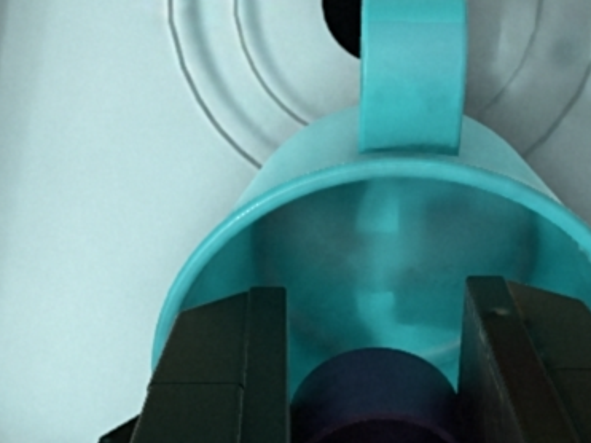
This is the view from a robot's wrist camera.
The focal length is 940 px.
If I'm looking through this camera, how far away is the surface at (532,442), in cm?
Close to 8.1 cm.
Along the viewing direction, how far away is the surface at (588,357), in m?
0.092 m or so.
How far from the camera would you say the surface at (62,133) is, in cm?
About 15.3 cm from the camera.
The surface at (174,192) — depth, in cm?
I'd estimate 15.7 cm.
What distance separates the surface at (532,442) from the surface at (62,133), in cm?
9.9 cm or so.
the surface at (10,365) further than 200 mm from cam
Nope.
